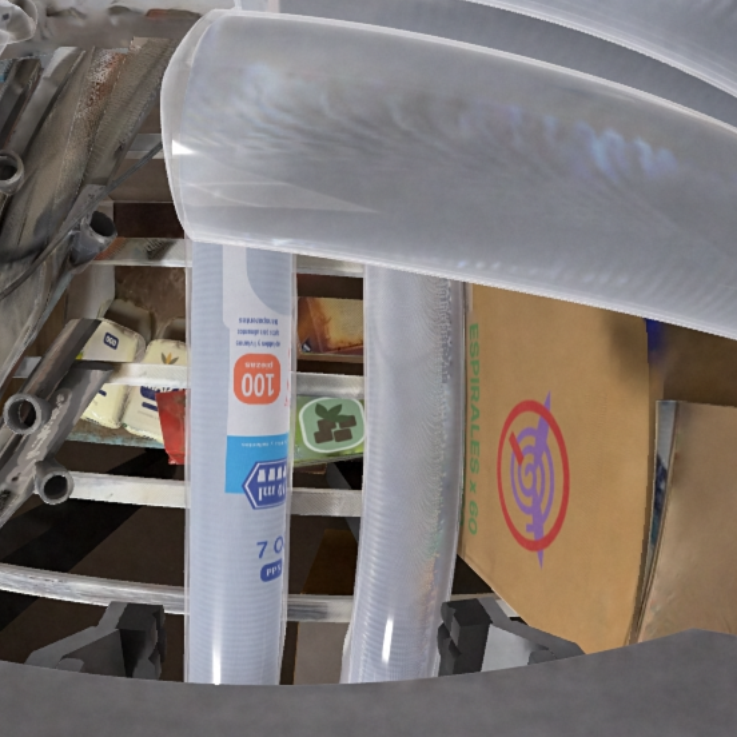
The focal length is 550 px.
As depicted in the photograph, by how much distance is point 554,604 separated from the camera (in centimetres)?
25.3

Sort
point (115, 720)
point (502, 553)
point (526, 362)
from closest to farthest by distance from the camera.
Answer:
point (115, 720)
point (526, 362)
point (502, 553)

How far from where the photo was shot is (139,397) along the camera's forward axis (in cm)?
86.9

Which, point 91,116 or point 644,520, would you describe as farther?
point 91,116

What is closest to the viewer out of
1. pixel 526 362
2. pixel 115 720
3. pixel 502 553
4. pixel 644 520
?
pixel 115 720

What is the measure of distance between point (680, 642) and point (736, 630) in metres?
0.147

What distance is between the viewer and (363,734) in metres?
0.079

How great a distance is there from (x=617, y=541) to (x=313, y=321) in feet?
1.883

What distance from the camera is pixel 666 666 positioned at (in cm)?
9.3

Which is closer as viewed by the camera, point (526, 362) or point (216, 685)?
point (216, 685)

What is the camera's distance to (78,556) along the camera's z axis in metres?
1.270

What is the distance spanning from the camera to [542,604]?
265 millimetres

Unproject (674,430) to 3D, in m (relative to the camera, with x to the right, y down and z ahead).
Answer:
(0.111, 0.021, 0.178)

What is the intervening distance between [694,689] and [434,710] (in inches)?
2.11

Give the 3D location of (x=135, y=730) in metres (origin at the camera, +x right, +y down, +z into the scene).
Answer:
(-0.036, 0.061, 0.072)

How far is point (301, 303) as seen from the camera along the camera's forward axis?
735mm

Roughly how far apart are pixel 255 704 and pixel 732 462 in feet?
0.638

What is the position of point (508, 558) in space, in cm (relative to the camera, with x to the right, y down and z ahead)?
(8.6, 11.2, 31.3)

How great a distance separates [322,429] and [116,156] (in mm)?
437

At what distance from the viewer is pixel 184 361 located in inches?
34.76

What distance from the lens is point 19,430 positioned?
325 mm

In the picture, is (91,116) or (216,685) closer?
(216,685)

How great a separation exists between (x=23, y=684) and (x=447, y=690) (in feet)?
0.262
